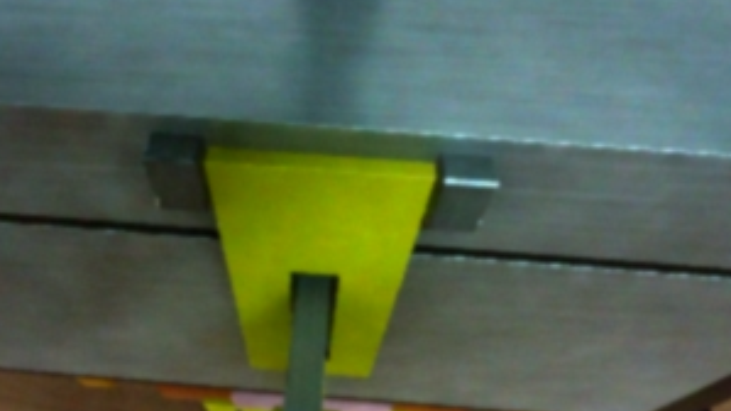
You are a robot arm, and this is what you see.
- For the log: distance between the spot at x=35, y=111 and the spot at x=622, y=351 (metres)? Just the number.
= 0.119
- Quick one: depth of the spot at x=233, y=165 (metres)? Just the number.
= 0.060
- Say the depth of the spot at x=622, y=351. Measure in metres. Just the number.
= 0.107
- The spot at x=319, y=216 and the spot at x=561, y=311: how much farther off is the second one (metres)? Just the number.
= 0.027
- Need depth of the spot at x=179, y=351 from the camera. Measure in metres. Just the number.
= 0.114
